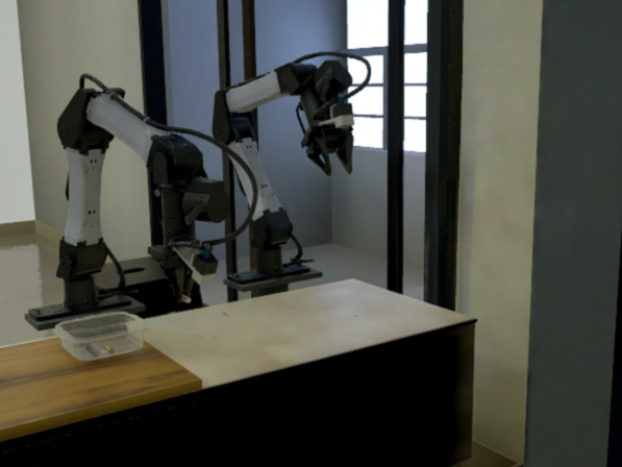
Give me the depth of the brown wooden board at pixel (21, 394). (Unit: metres)
=> 1.15 meters
Where along the depth axis is the clear plastic box at pixel (85, 345), counting from the camera (metres)?
=> 1.26 meters
what is distance of the spot at (141, 452) to the camera
(Unit: metres)
=> 1.16 meters
What's the depth to the spot at (431, 93) (metres)?
=> 1.86 meters
